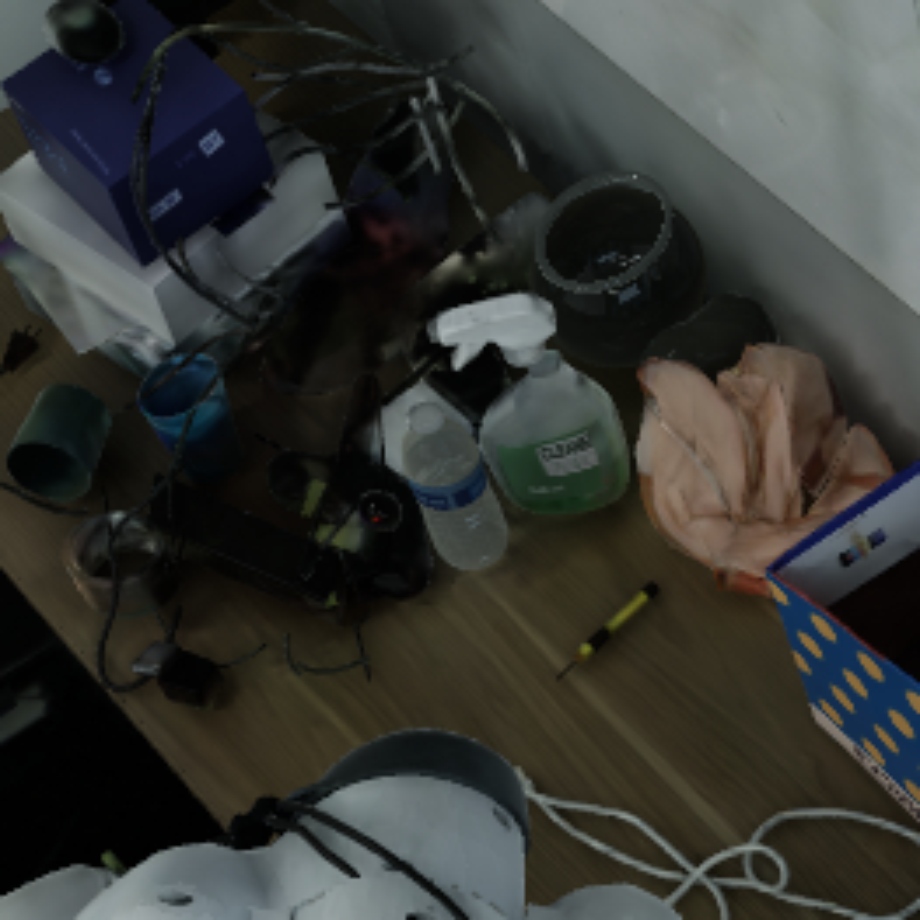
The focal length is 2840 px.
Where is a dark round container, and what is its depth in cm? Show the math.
Pixel: (585, 267)
Edge pixels: (550, 202), (666, 328)
Apparent size = √((666 − 550)² + (328 − 202)²) = 171 px
True size ≈ 15.5 cm
Depth = focal length × true size / apparent size = 2840 × 15.5 / 171 = 257.4 cm
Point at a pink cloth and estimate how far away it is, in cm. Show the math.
Pixel: (708, 487)
Edge pixels: (658, 529), (823, 363)
Apparent size = √((823 − 658)² + (529 − 363)²) = 234 px
True size ≈ 20.7 cm
Depth = focal length × true size / apparent size = 2840 × 20.7 / 234 = 251.2 cm
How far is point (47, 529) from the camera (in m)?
2.526
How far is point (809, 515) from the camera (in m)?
2.395
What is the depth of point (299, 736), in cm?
236.1
